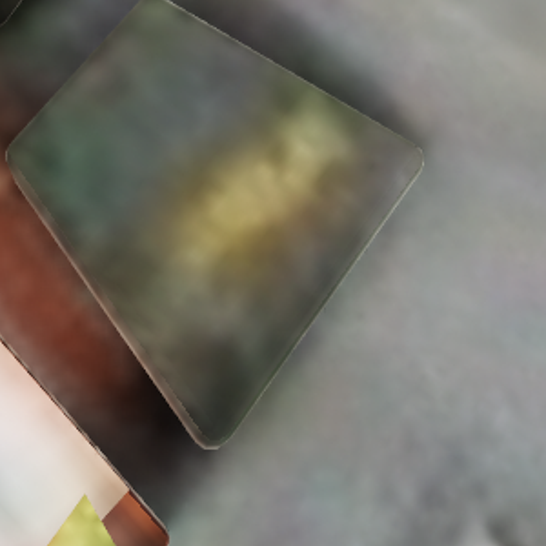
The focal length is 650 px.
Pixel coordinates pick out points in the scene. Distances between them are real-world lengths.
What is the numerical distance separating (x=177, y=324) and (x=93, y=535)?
0.291ft

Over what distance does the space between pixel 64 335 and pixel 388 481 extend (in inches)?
6.14

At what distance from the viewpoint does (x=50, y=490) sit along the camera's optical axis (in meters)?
0.206

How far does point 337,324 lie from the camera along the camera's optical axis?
30.8 cm

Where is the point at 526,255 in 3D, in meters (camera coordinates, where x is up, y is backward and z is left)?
(0.009, -0.339, -0.136)

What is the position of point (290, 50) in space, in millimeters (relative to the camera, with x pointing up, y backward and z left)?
(108, -351, -11)

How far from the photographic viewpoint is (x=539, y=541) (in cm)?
28.8

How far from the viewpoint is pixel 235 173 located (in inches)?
11.37

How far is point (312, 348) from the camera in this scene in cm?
30.1

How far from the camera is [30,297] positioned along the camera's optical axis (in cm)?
28.8

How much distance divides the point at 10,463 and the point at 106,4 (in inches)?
8.81

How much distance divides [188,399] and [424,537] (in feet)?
0.424

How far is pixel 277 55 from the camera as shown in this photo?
0.349m

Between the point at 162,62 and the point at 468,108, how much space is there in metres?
0.164

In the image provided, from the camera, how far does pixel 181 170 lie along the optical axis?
0.934 feet

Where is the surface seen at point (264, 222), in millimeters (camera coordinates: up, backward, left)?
(19, -284, 2)

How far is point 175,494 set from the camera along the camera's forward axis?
269mm
